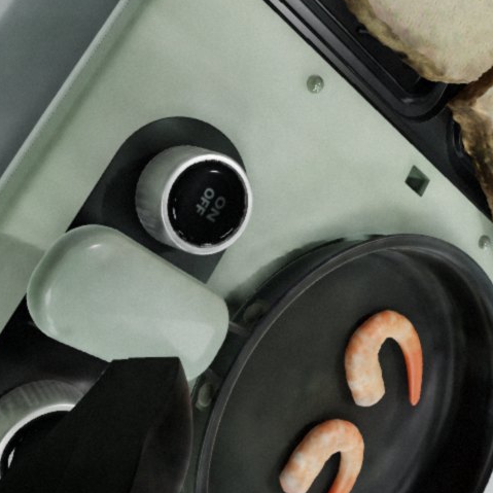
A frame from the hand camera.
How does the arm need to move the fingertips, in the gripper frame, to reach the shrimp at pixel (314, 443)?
Left: 18 mm, down: 108 mm and forward: 119 mm
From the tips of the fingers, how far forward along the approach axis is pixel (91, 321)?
40 mm
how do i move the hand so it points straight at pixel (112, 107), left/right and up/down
Left: 77 mm and up: 34 mm
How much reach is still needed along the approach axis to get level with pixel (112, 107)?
93 mm
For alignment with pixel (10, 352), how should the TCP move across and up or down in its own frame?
Left: 103 mm and down: 32 mm
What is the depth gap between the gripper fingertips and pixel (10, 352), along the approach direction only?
61 mm
